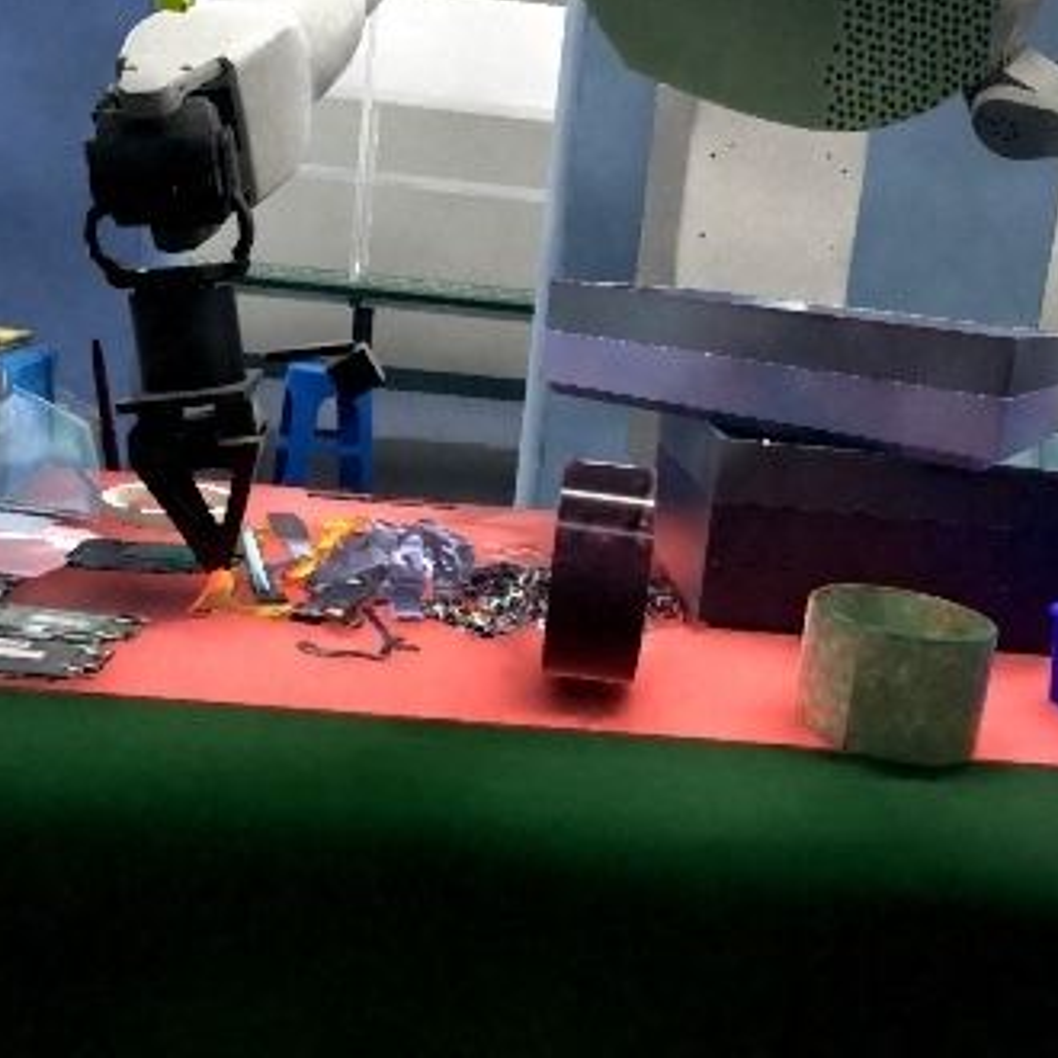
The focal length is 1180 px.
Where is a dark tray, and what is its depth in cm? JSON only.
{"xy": [652, 379], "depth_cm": 78.4}
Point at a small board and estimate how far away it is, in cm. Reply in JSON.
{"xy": [168, 556], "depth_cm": 67.0}
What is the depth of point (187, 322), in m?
0.626
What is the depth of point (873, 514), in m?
0.716
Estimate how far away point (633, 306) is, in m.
0.787
